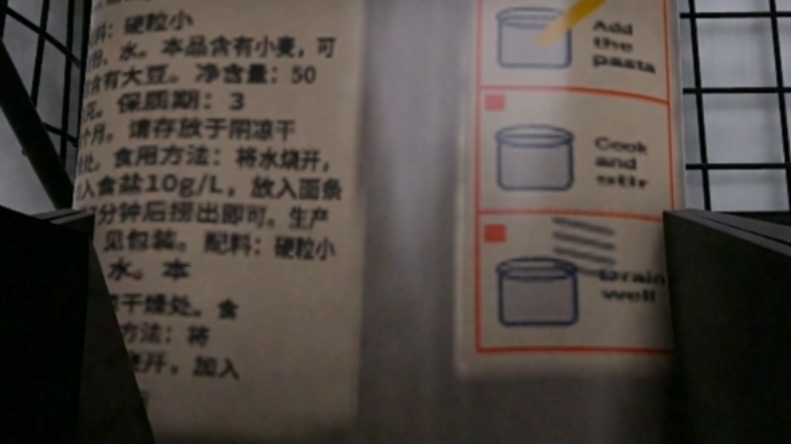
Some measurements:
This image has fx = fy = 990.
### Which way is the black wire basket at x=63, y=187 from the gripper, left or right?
left

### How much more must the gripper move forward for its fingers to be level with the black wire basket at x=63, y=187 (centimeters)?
1.0 cm

